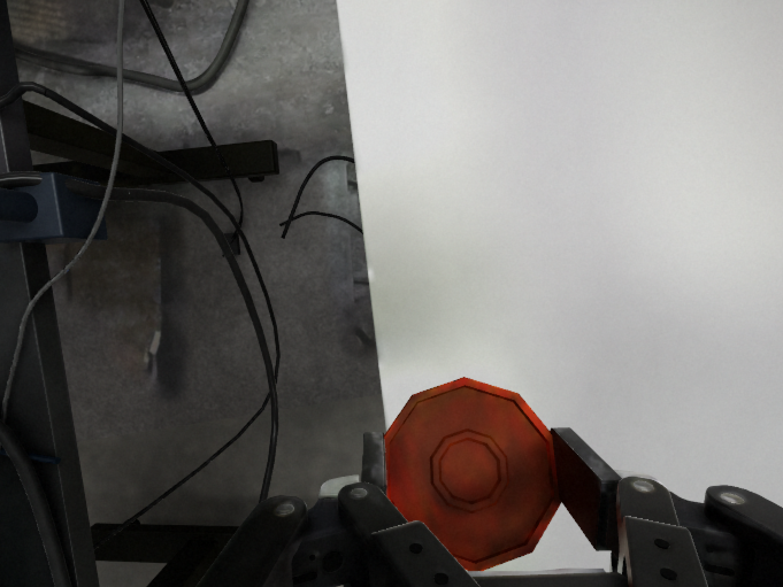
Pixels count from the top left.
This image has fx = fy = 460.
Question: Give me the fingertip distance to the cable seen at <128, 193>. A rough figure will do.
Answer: That's about 0.39m.

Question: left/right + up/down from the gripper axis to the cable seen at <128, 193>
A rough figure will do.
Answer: The gripper should go 0.25m left and 0.11m up.

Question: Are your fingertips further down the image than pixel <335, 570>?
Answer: No.

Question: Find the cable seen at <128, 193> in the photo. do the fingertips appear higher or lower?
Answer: The fingertips are lower in the photo.

